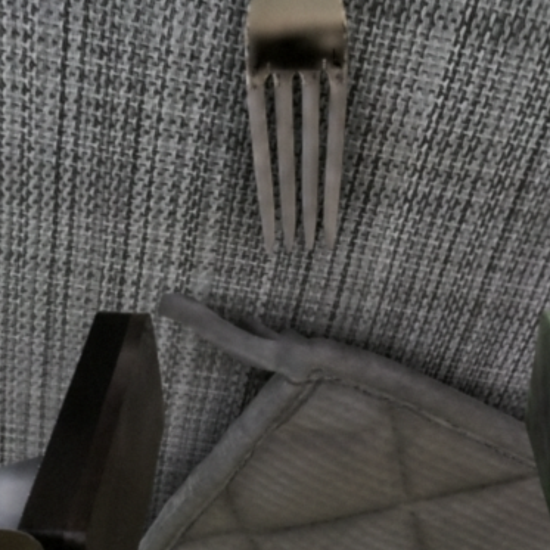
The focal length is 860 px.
- I want to know how far the point at (348, 392) is from the camera. Answer in a sentence.
- The point at (348, 392) has a depth from the camera of 24.2 centimetres.
- How far off is the silver fork at pixel (298, 27) from whoever took this picture? Answer in a sentence.
- The silver fork at pixel (298, 27) has a depth from the camera of 18.9 centimetres.
- Compute the norm of the vector from the silver fork at pixel (298, 27) to the point at (304, 263). Answer in a sentence.
- A string stretched from the silver fork at pixel (298, 27) to the point at (304, 263) would measure 6.5 centimetres.
